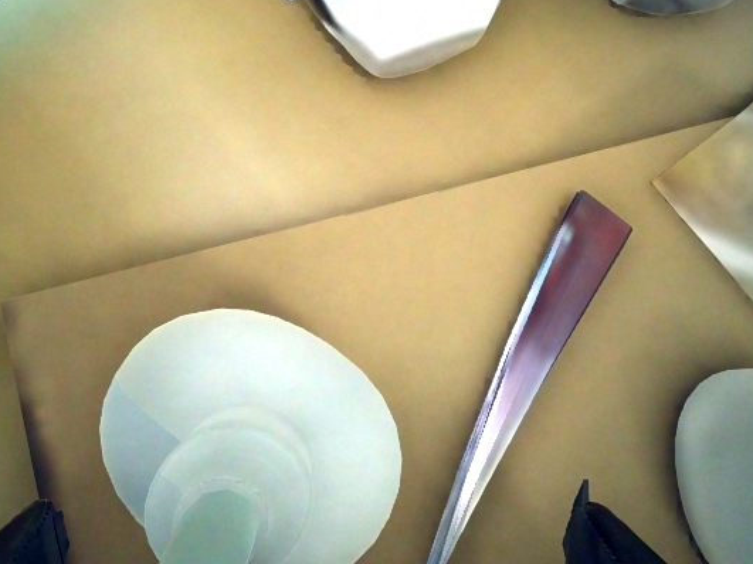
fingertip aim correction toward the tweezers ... 4.4 centimetres to the right and 0.1 centimetres up
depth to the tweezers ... 13.0 centimetres
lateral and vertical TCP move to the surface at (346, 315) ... 0.5 centimetres to the right and 0.7 centimetres up
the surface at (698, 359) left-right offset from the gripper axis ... 8.6 centimetres to the right
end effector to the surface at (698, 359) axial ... 4.7 centimetres
